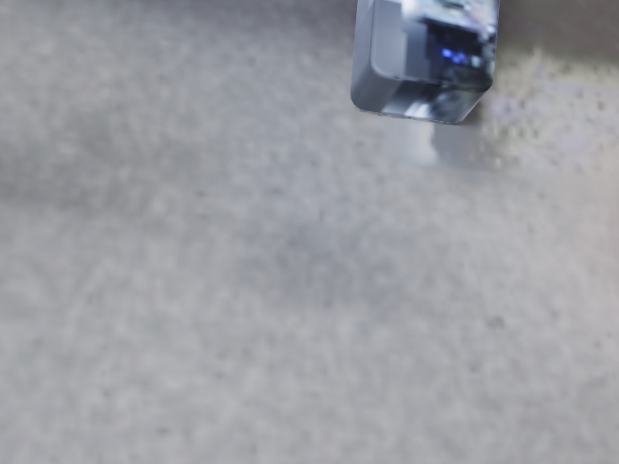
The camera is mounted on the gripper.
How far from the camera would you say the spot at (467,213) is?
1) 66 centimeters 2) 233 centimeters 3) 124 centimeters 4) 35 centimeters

1

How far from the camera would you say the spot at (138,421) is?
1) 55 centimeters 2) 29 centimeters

1

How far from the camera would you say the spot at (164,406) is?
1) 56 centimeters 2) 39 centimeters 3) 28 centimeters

1

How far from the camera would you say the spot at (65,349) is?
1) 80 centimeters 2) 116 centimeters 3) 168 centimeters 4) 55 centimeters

4

